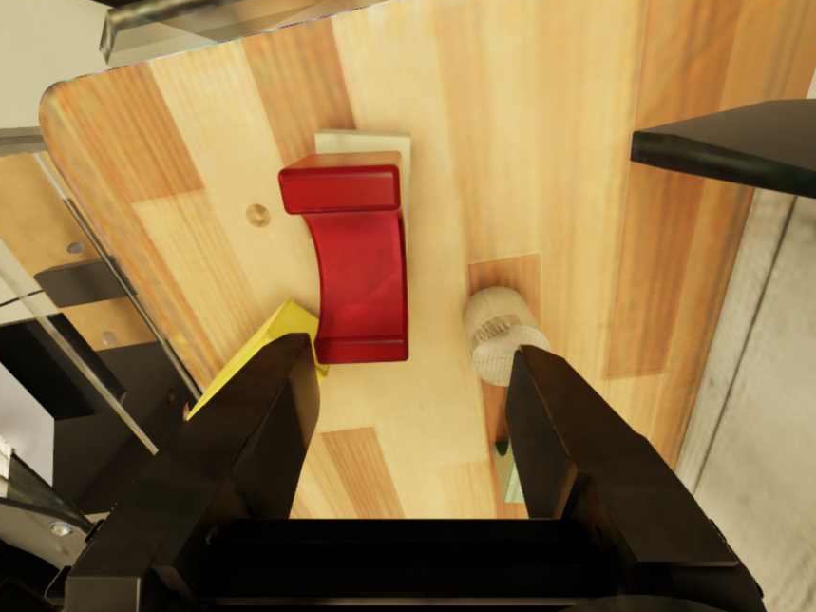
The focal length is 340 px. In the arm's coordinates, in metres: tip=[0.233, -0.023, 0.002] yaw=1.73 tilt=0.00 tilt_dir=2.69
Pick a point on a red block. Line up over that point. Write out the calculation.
Red block: at (368, 214)
Where the gripper would land: (411, 280)
Offset right in the image ≈ -0.012 m
Offset up in the image ≈ 0.038 m
Image right, in the arm's axes = (cos(yaw), sin(yaw)) = (cos(1.73), sin(1.73)) = (-0.159, 0.987)
Image up, in the arm's axes = (-sin(yaw), cos(yaw)) = (-0.987, -0.159)
Move = offset right * image right + offset up * image up = -0.012 * (-0.159, 0.987) + 0.038 * (-0.987, -0.159) = (-0.036, -0.018) m
Goal = tip + move = (0.233, -0.023) + (-0.036, -0.018) = (0.197, -0.041) m
Length of the move = sqrt((-0.036)^2 + (-0.018)^2) = 0.040 m
Lined up before the move (within 0.02 m)? 0.040 >= 0.02, so no
